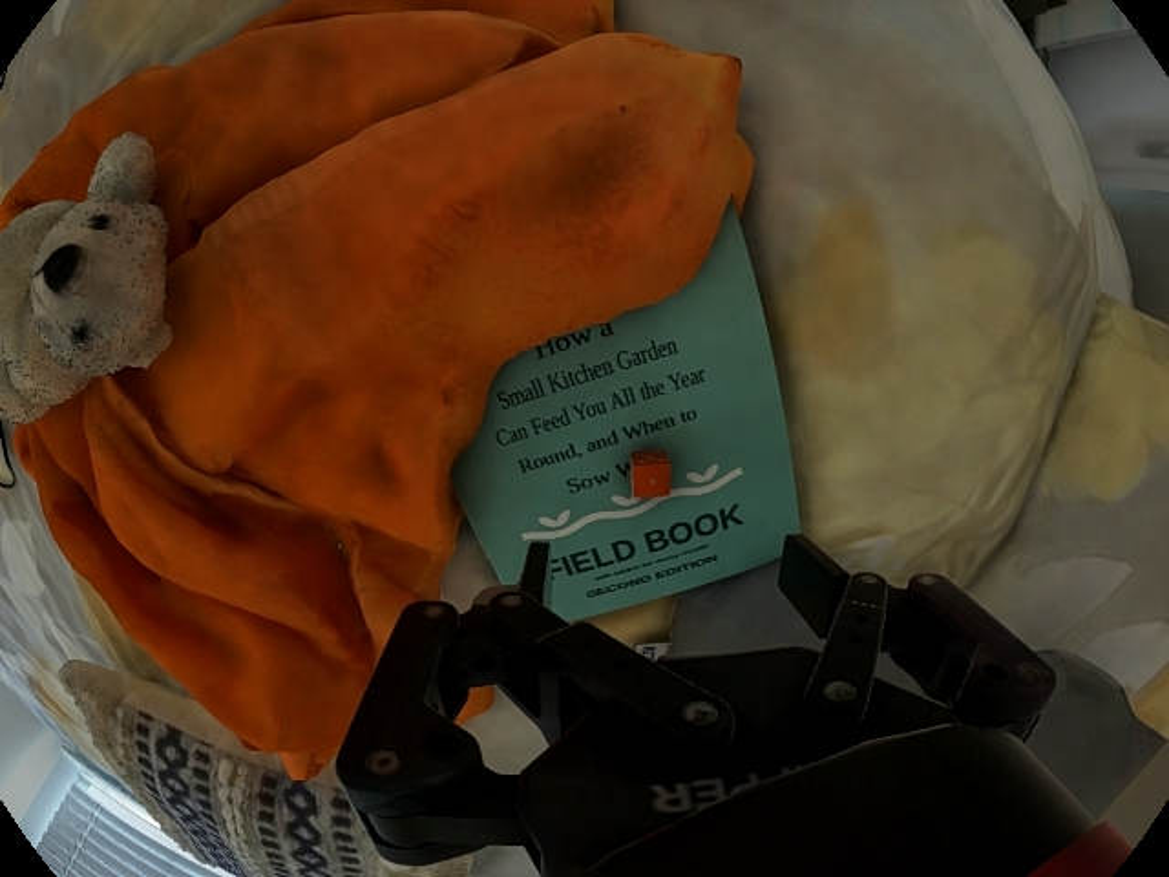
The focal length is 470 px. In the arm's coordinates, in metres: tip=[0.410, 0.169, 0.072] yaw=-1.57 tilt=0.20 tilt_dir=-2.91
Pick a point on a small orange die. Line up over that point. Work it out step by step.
Small orange die: pixel (654, 479)
Going straight down, the gripper lands at: (640, 482)
Offset right in the picture ~ 0.002 m
Offset up in the picture ~ 0.010 m
Picture right, in the arm's axes = (cos(yaw), sin(yaw)) = (cos(-1.57), sin(-1.57)) = (0.001, -1.000)
Picture up, in the arm's axes = (-sin(yaw), cos(yaw)) = (1.000, 0.001)
Move = offset right * picture right + offset up * picture up = 0.002 * (0.001, -1.000) + 0.010 * (1.000, 0.001) = (0.010, -0.002) m
Target = tip + move = (0.410, 0.169) + (0.010, -0.002) = (0.420, 0.167) m
Length of the move = sqrt(0.010**2 + (-0.002)**2) = 0.010 m
Lined up already (within 0.02 m)? 0.010 < 0.02, so yes
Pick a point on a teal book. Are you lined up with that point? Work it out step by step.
Teal book: pixel (587, 435)
Going straight down, the gripper lands at: (640, 482)
Offset right in the picture ~ -0.026 m
Offset up in the picture ~ 0.023 m
Picture right, in the arm's axes = (cos(yaw), sin(yaw)) = (cos(-1.57), sin(-1.57)) = (0.001, -1.000)
Picture up, in the arm's axes = (-sin(yaw), cos(yaw)) = (1.000, 0.001)
Move = offset right * picture right + offset up * picture up = -0.026 * (0.001, -1.000) + 0.023 * (1.000, 0.001) = (0.023, 0.026) m
Target = tip + move = (0.410, 0.169) + (0.023, 0.026) = (0.433, 0.195) m
Length of the move = sqrt(0.023**2 + 0.026**2) = 0.035 m
Lined up (within 0.02 m)? 0.035 >= 0.02, so no
